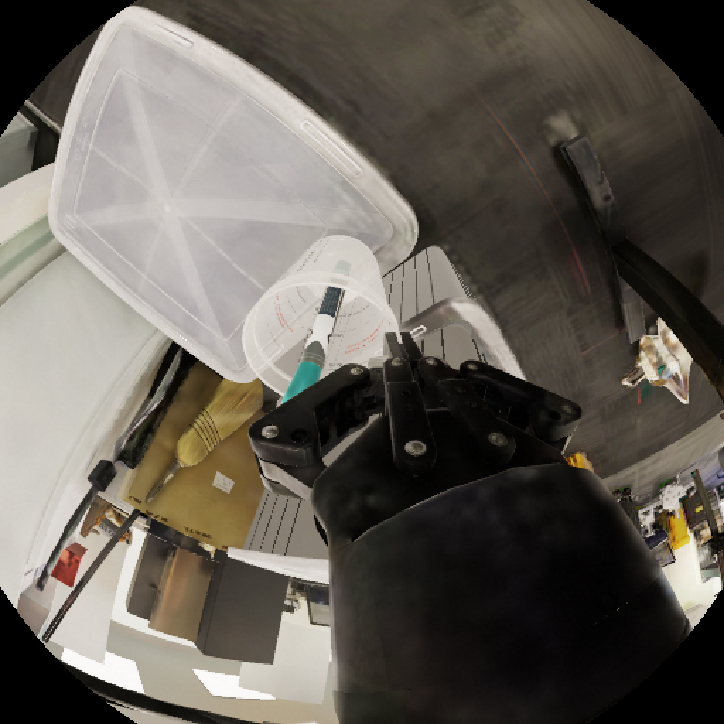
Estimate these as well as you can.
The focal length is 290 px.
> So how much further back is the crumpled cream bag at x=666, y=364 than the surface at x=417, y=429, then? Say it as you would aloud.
Fifty-two centimetres.
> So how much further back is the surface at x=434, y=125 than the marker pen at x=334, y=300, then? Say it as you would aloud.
Twenty-two centimetres.
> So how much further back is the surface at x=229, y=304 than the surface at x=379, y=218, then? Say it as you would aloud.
Eleven centimetres.
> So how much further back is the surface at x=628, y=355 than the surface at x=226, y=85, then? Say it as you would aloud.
Fifty-four centimetres.
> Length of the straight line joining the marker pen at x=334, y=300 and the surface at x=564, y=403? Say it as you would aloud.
Sixteen centimetres.
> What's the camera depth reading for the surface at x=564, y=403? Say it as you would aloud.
Ten centimetres.
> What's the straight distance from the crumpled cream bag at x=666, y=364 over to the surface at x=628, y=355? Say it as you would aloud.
Sixteen centimetres.
